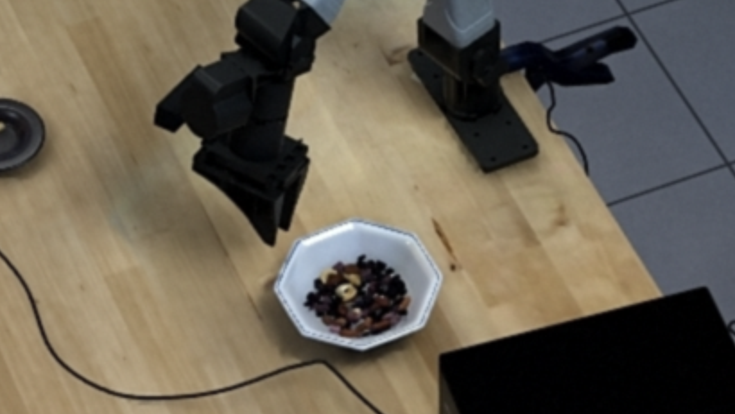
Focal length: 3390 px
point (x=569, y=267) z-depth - 3.64 m.
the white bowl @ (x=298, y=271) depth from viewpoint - 3.60 m.
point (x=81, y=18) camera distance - 3.90 m.
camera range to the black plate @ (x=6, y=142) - 3.77 m.
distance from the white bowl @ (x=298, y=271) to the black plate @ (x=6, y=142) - 0.40 m.
